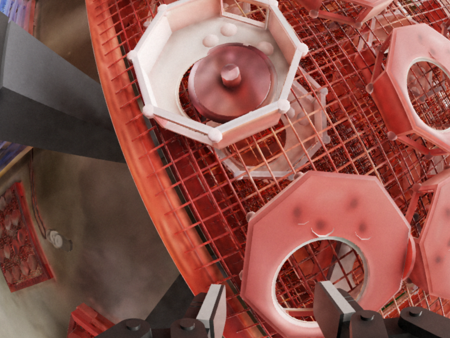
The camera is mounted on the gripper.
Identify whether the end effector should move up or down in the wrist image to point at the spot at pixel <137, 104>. Up
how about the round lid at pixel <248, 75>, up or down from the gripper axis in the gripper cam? Up
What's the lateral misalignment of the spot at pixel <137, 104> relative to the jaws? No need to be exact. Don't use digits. Left twelve centimetres
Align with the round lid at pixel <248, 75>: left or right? Left
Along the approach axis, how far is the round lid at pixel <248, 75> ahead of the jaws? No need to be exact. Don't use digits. Six centimetres
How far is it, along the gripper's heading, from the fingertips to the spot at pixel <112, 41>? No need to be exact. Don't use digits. Seven centimetres
